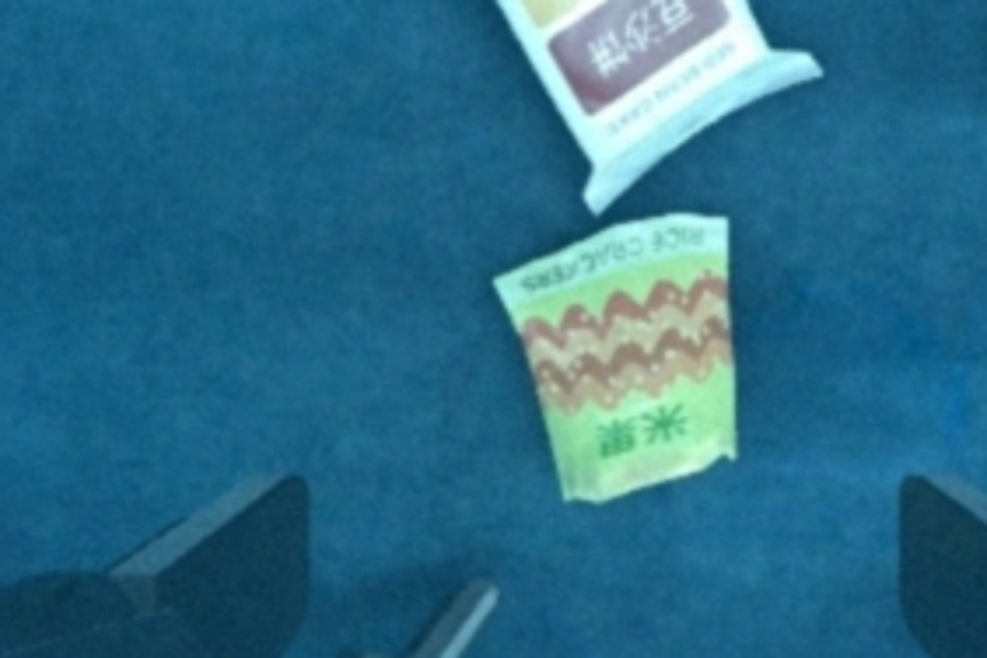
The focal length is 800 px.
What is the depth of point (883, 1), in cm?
28.9
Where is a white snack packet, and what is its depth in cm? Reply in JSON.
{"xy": [645, 33], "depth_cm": 26.4}
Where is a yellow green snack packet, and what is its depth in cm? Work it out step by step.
Pixel: (579, 323)
Edges: (603, 231), (684, 475)
Size in the image = √((684 - 603)² + (475 - 231)²) = 257 px
True size ≈ 9.0 cm
Distance = focal length × true size / size in the image = 800 × 9.0 / 257 = 28.0 cm
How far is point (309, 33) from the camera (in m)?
0.292
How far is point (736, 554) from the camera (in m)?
0.344
